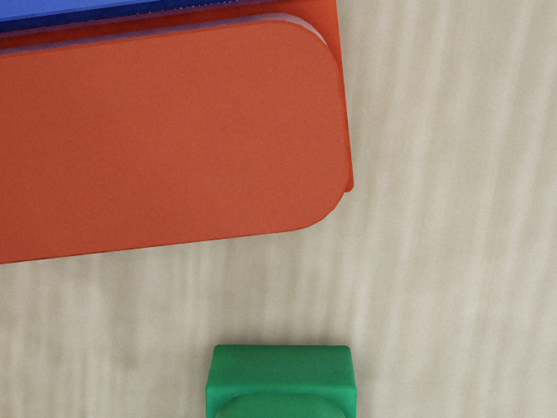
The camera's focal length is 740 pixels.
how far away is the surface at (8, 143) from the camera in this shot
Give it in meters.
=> 0.097 m.
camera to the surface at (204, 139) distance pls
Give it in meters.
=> 0.096 m.
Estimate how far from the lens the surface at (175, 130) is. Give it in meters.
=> 0.096 m.
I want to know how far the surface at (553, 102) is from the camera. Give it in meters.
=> 0.154 m.
